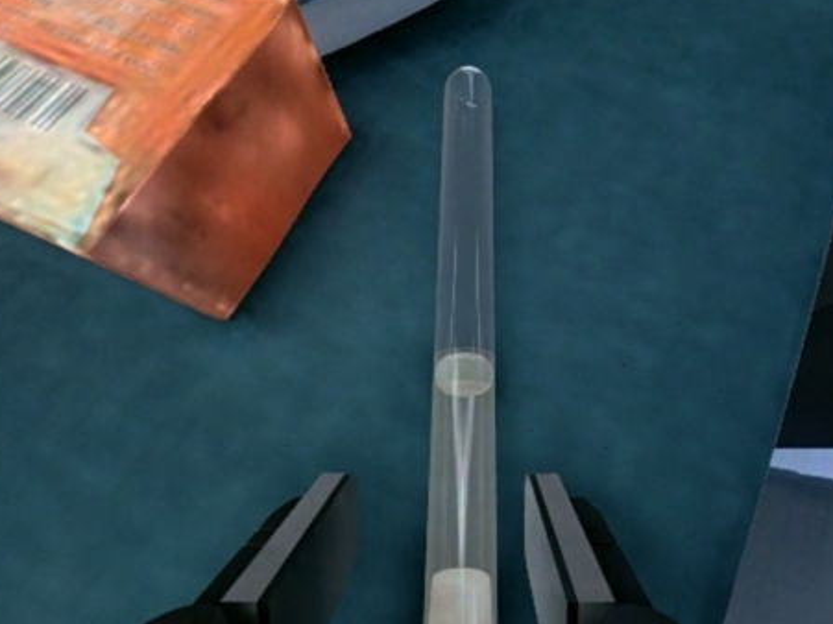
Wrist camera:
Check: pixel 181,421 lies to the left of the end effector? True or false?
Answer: True.
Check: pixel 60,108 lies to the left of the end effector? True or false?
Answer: True.
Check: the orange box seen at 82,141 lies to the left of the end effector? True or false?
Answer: True.
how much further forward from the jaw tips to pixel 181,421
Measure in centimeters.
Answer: Pixel 181,421 lies ahead of the gripper tips, along the gripper axis, by 3.9 cm.
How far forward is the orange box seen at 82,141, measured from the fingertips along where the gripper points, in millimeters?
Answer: Ignoring sideways offset, the orange box seen at 82,141 is ahead of the fingertips along the approach axis by 18 mm.
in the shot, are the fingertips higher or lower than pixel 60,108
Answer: The fingertips are lower in the shot.
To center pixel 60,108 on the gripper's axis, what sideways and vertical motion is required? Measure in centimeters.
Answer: The sideways and vertical offset from the gripper's axis to pixel 60,108 is 9.3 cm to the left and 9.5 cm up.
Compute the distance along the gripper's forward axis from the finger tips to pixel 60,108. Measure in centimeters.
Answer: Only counting the approach direction, pixel 60,108 is forward of the fingertip plane by 2.2 cm.
